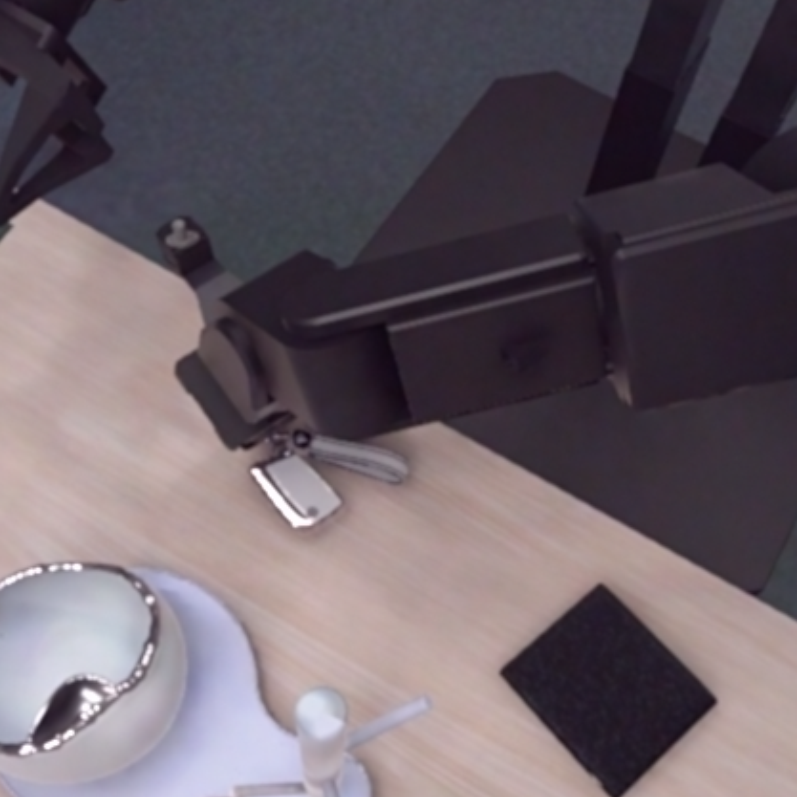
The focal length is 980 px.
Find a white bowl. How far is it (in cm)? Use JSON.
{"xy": [35, 635], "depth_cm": 61.7}
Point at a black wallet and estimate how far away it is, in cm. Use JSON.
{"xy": [606, 656], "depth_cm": 65.8}
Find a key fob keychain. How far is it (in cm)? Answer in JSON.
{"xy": [310, 513], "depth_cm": 67.9}
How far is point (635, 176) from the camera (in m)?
0.964
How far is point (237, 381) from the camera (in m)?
0.550
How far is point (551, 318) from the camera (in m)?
0.469
